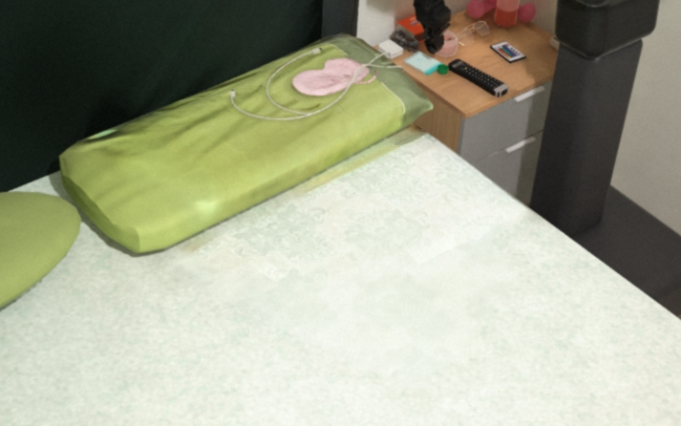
1. Now determine: the green pillow @ (118, 177) or the black tv remote @ (471, 72), which is farther from the camera?
black tv remote
2. Which is more close to camera, the pink pump bottle @ (505, 0) or the pink sleep mask @ (340, 74)?
pink sleep mask
3. Give the depth of the gold rimmed eyeglasses @ (465, 35) relative to the camera. (in meters) Leave out the unit.
3.58
4. distance from camera to the spot at pixel (401, 113) (meters)? Leave out the unit.
3.03
5. Tell me how far it is between the gold rimmed eyeglasses @ (465, 35) and the pink pump bottle @ (505, 0). (in meters) Leave out the unit.
0.15
6. What's the camera's distance to the spot at pixel (592, 244) (meters)? Leave out the unit.
3.35
7. What's the distance to the spot at pixel (537, 181) from the camera position (meters)? Leave out the unit.
3.32
8. How far into the scene is the spot at pixel (569, 144), counting from the camera (meters)? Leave out the unit.
3.16
